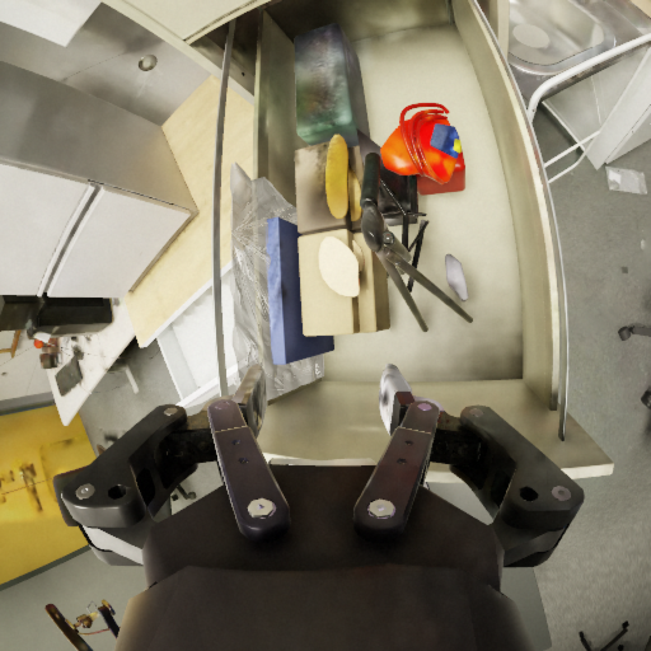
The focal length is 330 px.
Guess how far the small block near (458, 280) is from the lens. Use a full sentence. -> The camera sees the small block near (458, 280) at a depth of 36.0 cm.
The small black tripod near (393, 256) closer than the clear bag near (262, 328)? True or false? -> True.
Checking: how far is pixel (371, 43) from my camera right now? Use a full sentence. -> Pixel (371, 43) has a depth from the camera of 46.2 cm.
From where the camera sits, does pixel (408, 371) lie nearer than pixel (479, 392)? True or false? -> False.
